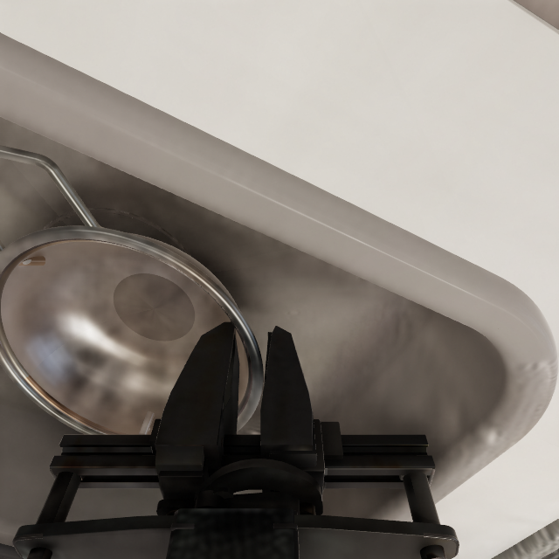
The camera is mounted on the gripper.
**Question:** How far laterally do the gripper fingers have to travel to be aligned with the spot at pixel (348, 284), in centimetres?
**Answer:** 3.6 centimetres to the right to line up with the spot at pixel (348, 284).

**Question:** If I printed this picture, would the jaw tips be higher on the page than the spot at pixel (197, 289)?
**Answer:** No.

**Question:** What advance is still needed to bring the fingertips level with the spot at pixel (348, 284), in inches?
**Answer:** Estimated 1.0 inches.

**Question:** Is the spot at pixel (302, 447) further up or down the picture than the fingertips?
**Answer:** In the picture, the spot at pixel (302, 447) appears further down.

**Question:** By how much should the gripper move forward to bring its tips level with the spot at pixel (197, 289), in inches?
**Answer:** Around 0.9 inches forward.

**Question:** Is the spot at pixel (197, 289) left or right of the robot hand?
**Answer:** Left, as far as I can tell.

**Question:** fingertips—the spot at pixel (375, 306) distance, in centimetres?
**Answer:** It measures 5.4 centimetres.

